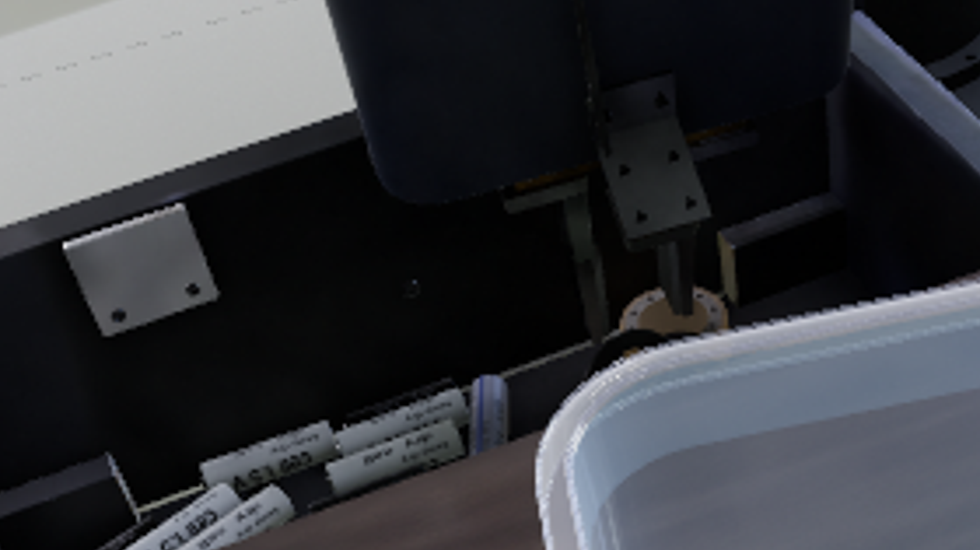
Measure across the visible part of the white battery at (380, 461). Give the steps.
Actual size ≈ 4.9 cm
Edge pixels: (329, 479), (458, 436)
Size in pixels = √((458 - 329)² + (479 - 436)²) = 136 px
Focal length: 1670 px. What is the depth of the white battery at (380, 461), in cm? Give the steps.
Distance = focal length × actual size / size in pixels = 1670 × 4.9 / 136 = 60.2 cm
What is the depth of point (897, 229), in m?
0.61
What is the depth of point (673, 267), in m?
0.60
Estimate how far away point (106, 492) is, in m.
0.59
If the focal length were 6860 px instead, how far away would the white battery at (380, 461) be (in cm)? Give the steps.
Distance = focal length × actual size / size in pixels = 6860 × 4.9 / 136 = 247.2 cm
